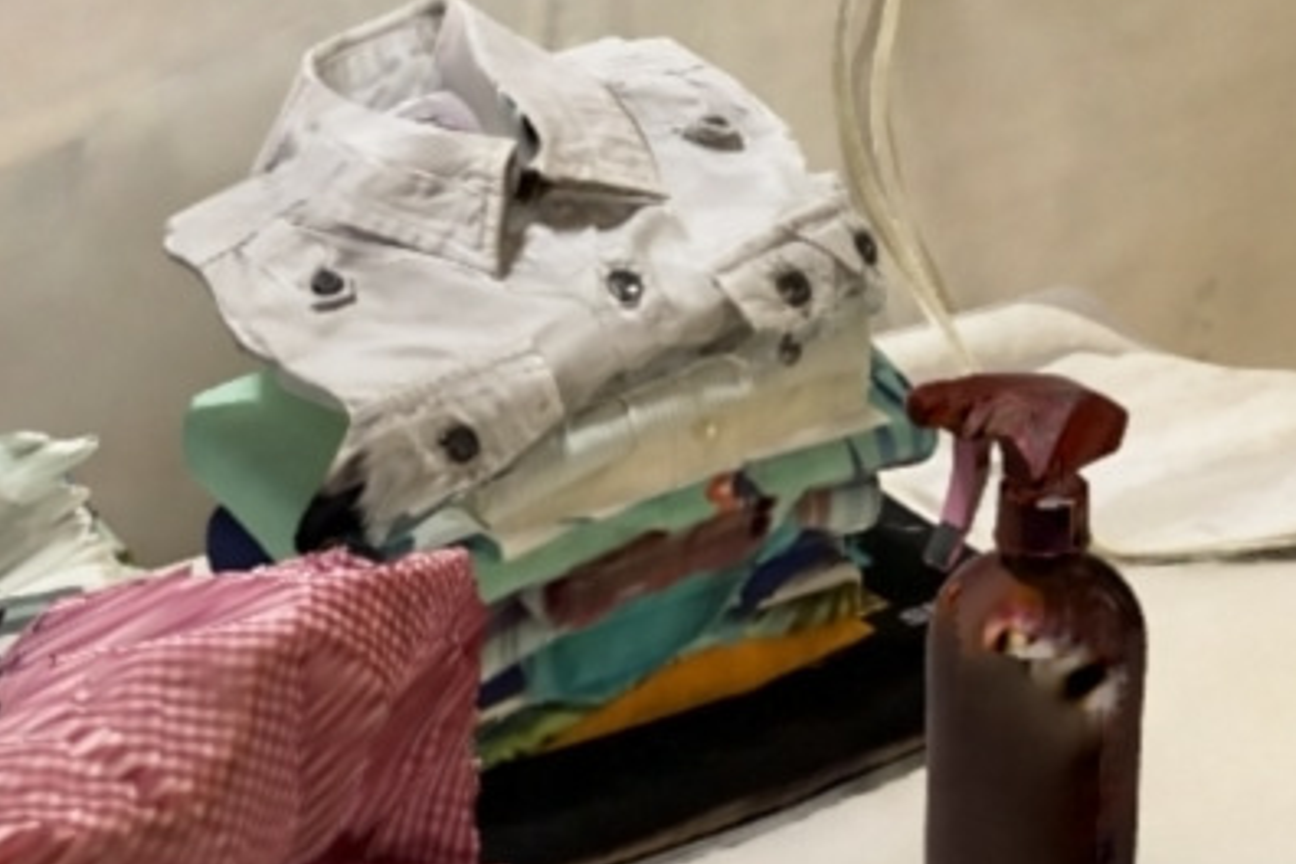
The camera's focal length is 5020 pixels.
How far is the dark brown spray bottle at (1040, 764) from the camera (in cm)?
163.4
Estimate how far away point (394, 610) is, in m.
1.288
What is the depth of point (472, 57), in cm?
179.4
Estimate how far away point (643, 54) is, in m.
1.823
